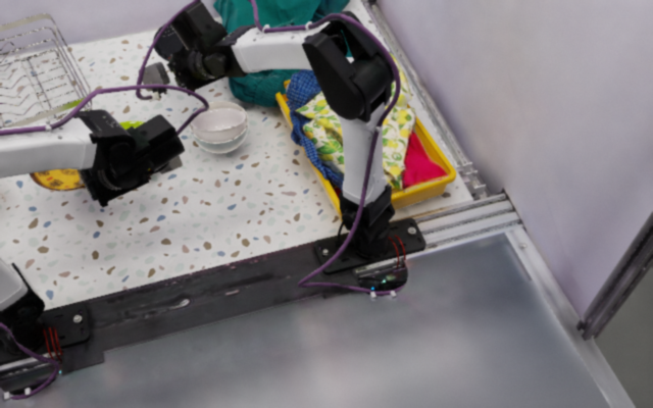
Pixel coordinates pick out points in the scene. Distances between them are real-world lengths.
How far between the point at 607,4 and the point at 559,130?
0.23 m

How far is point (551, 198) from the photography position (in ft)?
3.76

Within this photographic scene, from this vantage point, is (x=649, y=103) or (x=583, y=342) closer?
(x=649, y=103)

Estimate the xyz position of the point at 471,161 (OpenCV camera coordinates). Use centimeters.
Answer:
(31.1, -9.1, 141.8)

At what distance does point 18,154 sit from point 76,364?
0.41 meters

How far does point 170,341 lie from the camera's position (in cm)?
110.6

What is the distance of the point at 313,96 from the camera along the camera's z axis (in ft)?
4.47

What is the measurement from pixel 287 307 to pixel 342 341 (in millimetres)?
114

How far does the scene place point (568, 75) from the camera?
101.1cm

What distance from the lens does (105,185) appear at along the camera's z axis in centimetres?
104.9

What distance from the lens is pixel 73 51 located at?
155.0 cm

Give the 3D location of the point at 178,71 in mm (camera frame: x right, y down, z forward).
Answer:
(-266, -237, 1188)

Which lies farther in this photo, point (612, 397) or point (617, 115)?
point (612, 397)

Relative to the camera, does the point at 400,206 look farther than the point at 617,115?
Yes

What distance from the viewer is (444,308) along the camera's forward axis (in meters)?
1.15

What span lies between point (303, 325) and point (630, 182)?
55.9 centimetres

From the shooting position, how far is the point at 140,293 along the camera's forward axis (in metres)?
1.16

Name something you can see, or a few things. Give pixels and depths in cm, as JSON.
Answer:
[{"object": "white bowl", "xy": [216, 131], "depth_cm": 127.9}, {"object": "dish rack", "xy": [29, 20], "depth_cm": 144.9}, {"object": "red cloth", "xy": [424, 168], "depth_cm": 124.1}]
